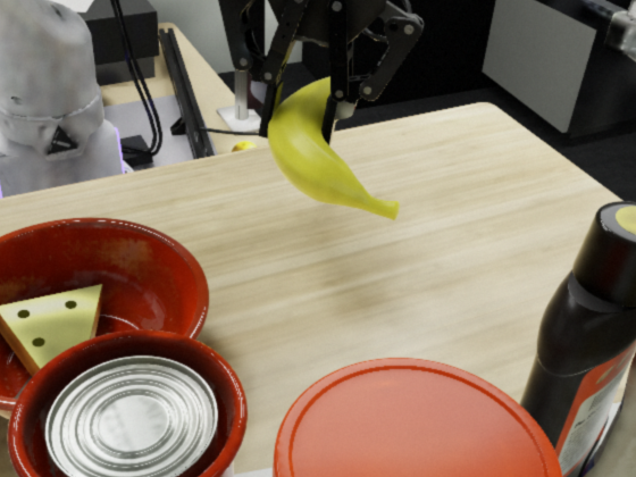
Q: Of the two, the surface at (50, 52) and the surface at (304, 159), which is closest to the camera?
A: The surface at (304, 159)
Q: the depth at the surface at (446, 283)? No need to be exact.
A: ~55 centimeters
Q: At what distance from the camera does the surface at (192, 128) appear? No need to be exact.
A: ~110 centimeters
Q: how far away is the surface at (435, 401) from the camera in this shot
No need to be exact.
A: ~27 centimeters
